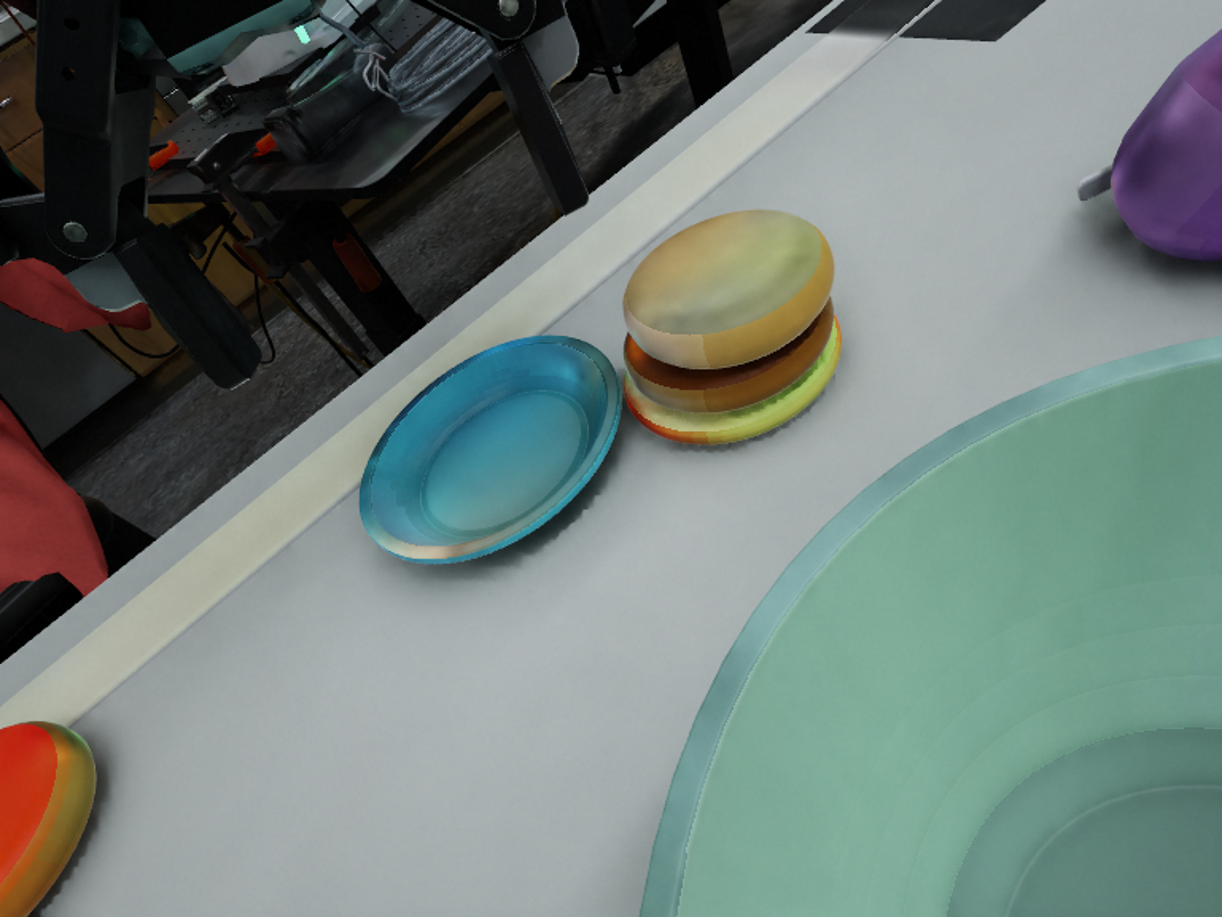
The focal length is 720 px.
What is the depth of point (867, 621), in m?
0.11
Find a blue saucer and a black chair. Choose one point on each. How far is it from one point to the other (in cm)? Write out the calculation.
Blue saucer: at (444, 462), depth ≈ 26.6 cm
Black chair: at (46, 589), depth ≈ 54.5 cm
Offset across the image ≈ 37.6 cm
Depth offset = 54.5 − 26.6 = 27.9 cm
Total distance = √(offset across the image² + depth offset²) = √(37.6² + 27.9²) = 46.8 cm
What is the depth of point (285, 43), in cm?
75.4
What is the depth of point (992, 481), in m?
0.11
